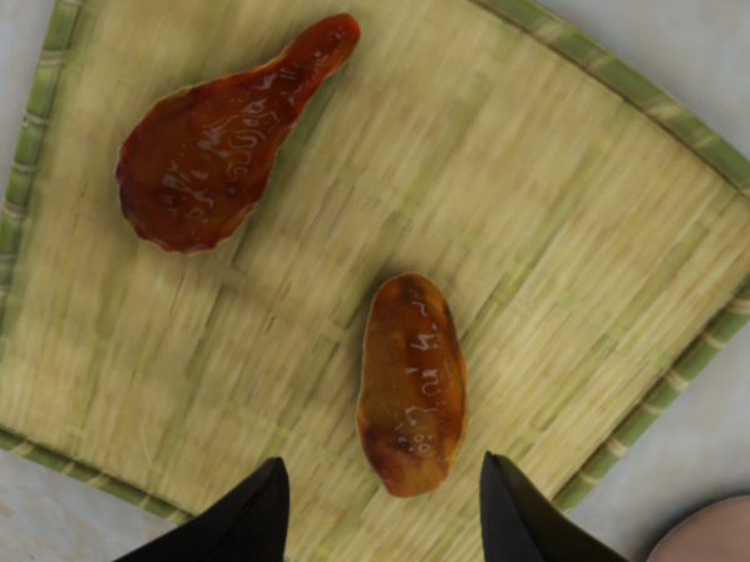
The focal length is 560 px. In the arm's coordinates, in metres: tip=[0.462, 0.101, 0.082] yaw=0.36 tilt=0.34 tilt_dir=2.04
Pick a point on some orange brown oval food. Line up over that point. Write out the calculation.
Orange brown oval food: at (396, 366)
Spot straight below the gripper: (397, 387)
Error right in the picture: about 0.000 m
Error up in the picture: about 0.006 m
Picture right, in the arm's axes = (cos(yaw), sin(yaw)) = (cos(0.36), sin(0.36)) = (0.936, 0.352)
Picture up, in the arm's axes = (-sin(yaw), cos(yaw)) = (-0.352, 0.936)
Move = error right * picture right + error up * picture up = 0.000 * (0.936, 0.352) + 0.006 * (-0.352, 0.936) = (-0.002, 0.006) m
Goal = tip + move = (0.462, 0.101) + (-0.002, 0.006) = (0.460, 0.107) m
Distance to move = sqrt((-0.002)^2 + 0.006^2) = 0.006 m
Lined up before moving (within 0.02 m)? 0.006 < 0.02, so yes
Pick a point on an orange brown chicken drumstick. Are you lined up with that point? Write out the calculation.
Orange brown chicken drumstick: at (207, 157)
Spot straight below the gripper: (397, 387)
Error right in the picture: about -0.043 m
Error up in the picture: about 0.062 m
Picture right, in the arm's axes = (cos(yaw), sin(yaw)) = (cos(0.36), sin(0.36)) = (0.936, 0.352)
Picture up, in the arm's axes = (-sin(yaw), cos(yaw)) = (-0.352, 0.936)
Move = error right * picture right + error up * picture up = -0.043 * (0.936, 0.352) + 0.062 * (-0.352, 0.936) = (-0.062, 0.043) m
Goal = tip + move = (0.462, 0.101) + (-0.062, 0.043) = (0.400, 0.144) m
Distance to move = sqrt((-0.062)^2 + 0.043^2) = 0.075 m
Lined up (within 0.02 m)? 0.075 >= 0.02, so no
